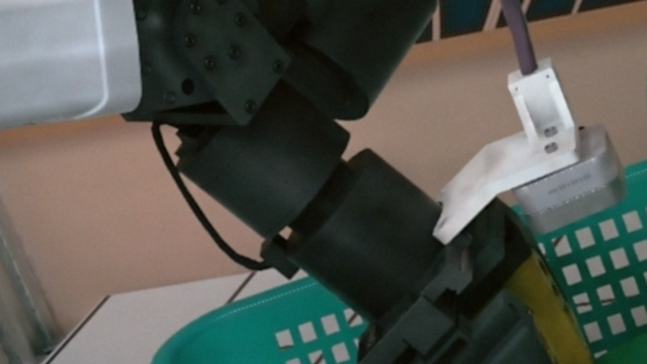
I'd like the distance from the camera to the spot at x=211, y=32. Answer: The depth is 4.7 ft.
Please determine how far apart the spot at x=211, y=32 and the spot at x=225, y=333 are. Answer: 0.9 ft or so.
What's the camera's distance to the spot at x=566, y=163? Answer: It's roughly 4.8 ft from the lens.
